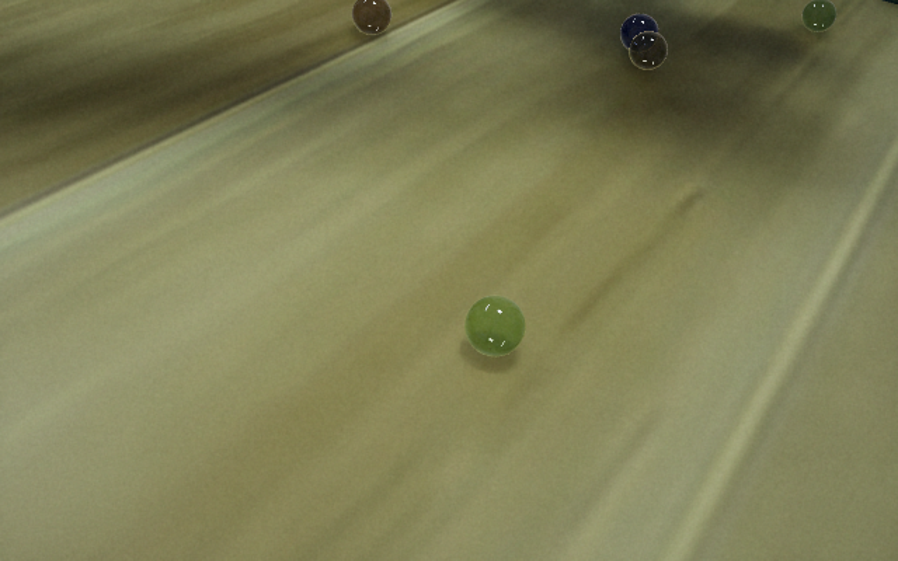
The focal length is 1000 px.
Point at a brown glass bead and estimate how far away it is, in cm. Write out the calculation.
Location: (373, 17)
Endpoints: (352, 17), (391, 17)
Apparent span = 391 - 352 = 39 px
True span ≈ 1.4 cm
Depth = focal length · true span / apparent span = 1000 · 1.4 / 39 = 35.9 cm
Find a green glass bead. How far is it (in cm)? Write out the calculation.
Location: (811, 17)
Endpoints: (801, 16), (835, 16)
Apparent span = 835 - 801 = 34 px
True span ≈ 1.4 cm
Depth = focal length · true span / apparent span = 1000 · 1.4 / 34 = 41.2 cm
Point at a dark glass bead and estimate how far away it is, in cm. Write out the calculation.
Location: (646, 44)
Endpoints: (628, 50), (667, 50)
Apparent span = 667 - 628 = 39 px
True span ≈ 1.4 cm
Depth = focal length · true span / apparent span = 1000 · 1.4 / 39 = 35.9 cm
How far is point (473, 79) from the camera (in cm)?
35.1
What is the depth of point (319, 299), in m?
0.242
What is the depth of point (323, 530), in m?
0.188
